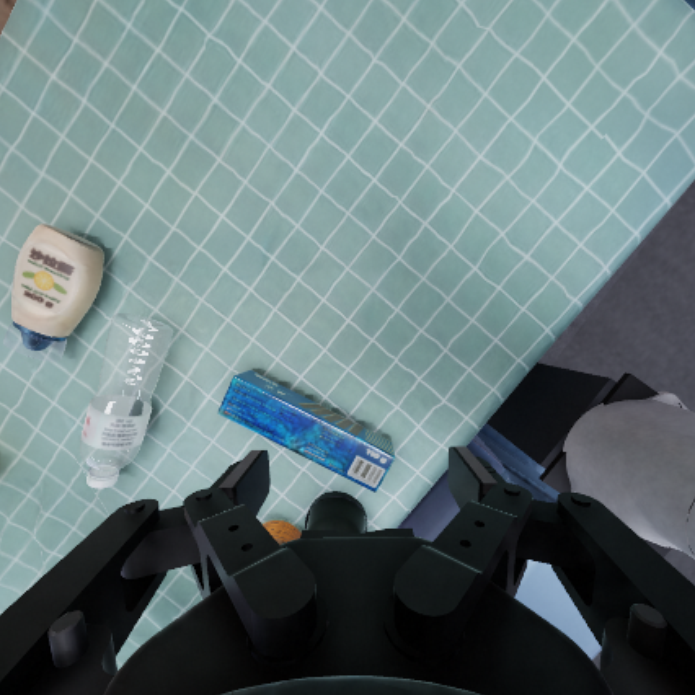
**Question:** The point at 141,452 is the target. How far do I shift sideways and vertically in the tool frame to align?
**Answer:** To line the gripper up with the point at 141,452 in its own frame, it should move 29.2cm to the left and 10.1cm down.

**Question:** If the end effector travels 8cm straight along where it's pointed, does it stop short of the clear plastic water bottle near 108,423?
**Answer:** Yes

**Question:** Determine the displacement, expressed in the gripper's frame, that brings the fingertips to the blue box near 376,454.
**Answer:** Move the gripper 1.9cm to the right, 7.9cm down and 18.9cm forward.

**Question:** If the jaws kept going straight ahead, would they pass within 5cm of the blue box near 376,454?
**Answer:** No

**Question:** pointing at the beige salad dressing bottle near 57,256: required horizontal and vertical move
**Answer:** Move 32.5cm to the left and 13.9cm up.

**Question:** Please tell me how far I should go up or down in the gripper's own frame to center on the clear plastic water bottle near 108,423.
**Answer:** In the tool frame, the vertical correction needed to align with the clear plastic water bottle near 108,423 is 4.2cm down.

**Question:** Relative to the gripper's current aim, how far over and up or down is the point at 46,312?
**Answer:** I'd say 34.8cm to the left and 8.1cm up.

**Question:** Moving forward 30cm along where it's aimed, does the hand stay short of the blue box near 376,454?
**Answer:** No

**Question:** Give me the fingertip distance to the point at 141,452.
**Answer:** It measures 39.3cm.

